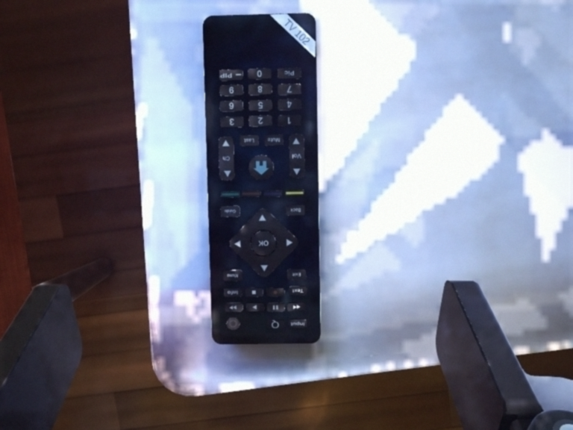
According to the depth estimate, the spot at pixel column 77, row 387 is seventy-eight centimetres from the camera.
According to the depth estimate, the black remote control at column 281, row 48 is twenty-seven centimetres from the camera.
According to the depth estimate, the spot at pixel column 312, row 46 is twenty-six centimetres from the camera.
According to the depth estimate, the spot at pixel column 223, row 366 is thirty-one centimetres from the camera.
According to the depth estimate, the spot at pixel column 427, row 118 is twenty-nine centimetres from the camera.
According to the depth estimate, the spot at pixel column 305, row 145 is twenty-seven centimetres from the camera.
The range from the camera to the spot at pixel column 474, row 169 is twenty-nine centimetres.
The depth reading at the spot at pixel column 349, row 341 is thirty centimetres.
